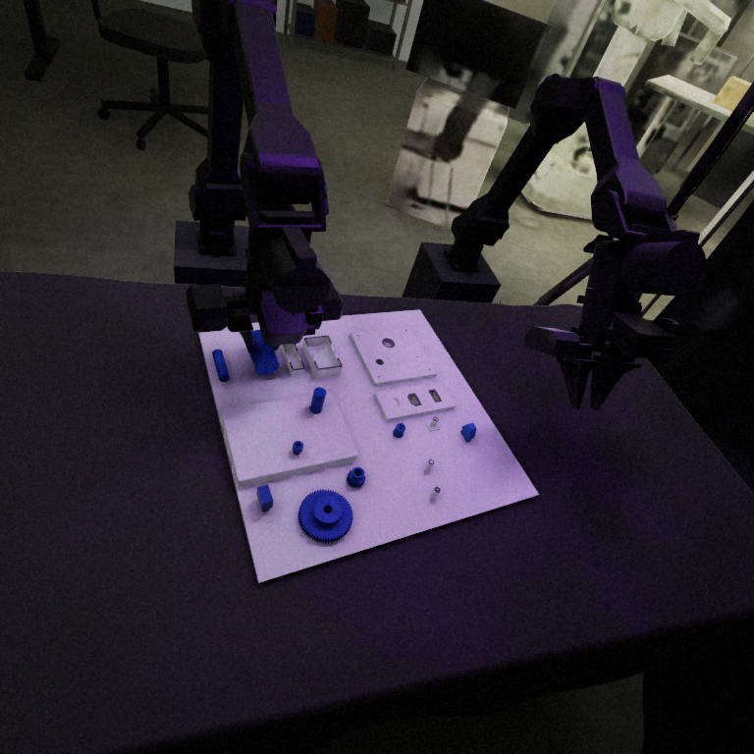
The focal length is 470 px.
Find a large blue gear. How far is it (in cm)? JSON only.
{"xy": [321, 522], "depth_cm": 52.5}
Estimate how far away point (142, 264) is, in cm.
187.6
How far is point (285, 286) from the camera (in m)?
0.46
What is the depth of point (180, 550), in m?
0.49
